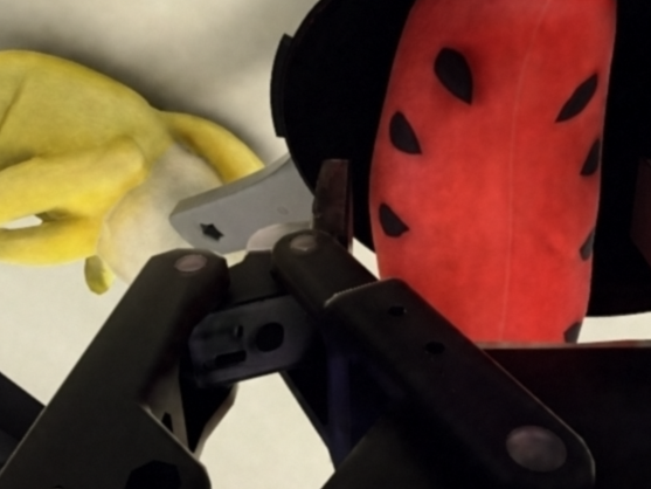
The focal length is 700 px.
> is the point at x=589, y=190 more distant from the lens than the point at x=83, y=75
no
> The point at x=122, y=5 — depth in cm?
25 cm
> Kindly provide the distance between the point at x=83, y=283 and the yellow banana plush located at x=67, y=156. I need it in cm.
17 cm
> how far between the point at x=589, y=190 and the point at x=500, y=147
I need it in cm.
3 cm
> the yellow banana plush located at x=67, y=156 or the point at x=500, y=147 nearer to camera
the point at x=500, y=147
